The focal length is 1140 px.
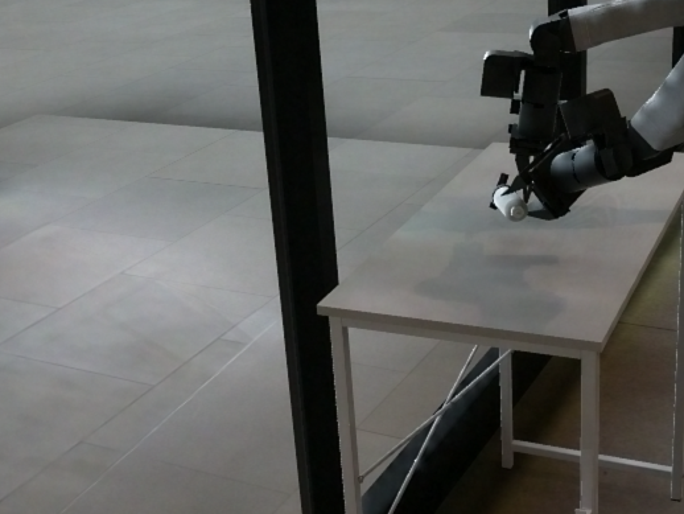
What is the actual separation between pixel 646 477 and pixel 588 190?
2.595 ft

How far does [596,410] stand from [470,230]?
1.426ft

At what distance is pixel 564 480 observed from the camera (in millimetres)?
2462

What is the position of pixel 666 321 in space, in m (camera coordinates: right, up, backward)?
(0.882, -0.176, -3.128)

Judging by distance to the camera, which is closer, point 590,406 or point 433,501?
point 590,406

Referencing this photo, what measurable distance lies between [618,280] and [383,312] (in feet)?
1.104

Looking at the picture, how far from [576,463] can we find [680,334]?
0.446m

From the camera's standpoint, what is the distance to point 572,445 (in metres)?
2.585

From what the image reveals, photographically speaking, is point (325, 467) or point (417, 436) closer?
point (325, 467)

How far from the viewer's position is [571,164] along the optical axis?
1.558 metres

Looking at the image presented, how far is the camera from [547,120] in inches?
69.79

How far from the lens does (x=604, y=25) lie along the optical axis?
170.4 cm

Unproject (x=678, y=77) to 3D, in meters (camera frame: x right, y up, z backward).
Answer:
(0.404, 0.216, -1.380)

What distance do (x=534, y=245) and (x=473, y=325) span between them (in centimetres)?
29.4

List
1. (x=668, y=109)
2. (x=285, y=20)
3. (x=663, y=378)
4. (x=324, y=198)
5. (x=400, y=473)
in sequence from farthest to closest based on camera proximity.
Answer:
(x=663, y=378) > (x=400, y=473) > (x=324, y=198) > (x=285, y=20) > (x=668, y=109)

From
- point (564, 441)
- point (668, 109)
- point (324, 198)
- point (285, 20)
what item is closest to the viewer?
point (668, 109)

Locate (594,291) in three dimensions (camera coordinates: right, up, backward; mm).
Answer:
(349, -47, -1585)

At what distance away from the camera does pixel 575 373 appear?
2.897 metres

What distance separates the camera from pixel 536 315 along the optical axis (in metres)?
1.529

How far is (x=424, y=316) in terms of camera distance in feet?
5.084

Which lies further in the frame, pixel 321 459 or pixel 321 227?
pixel 321 459

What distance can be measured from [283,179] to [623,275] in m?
0.541

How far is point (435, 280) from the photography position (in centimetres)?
165.8
